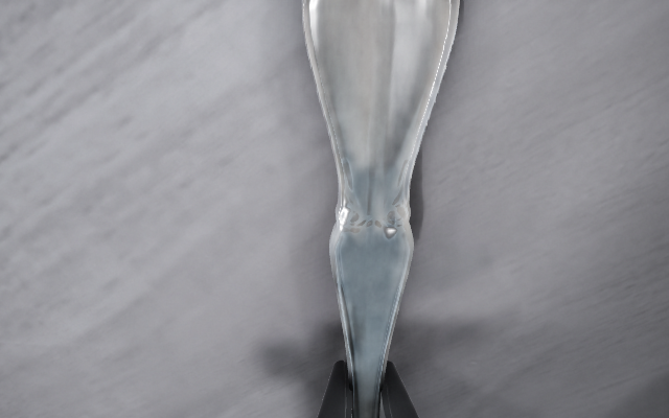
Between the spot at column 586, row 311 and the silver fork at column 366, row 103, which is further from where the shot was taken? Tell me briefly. The spot at column 586, row 311, by depth.
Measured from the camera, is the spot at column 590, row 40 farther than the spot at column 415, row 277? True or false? False
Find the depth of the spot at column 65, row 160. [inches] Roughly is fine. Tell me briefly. The camera is 4 inches from the spot at column 65, row 160.
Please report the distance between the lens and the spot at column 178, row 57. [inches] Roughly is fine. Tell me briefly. 4 inches, roughly.
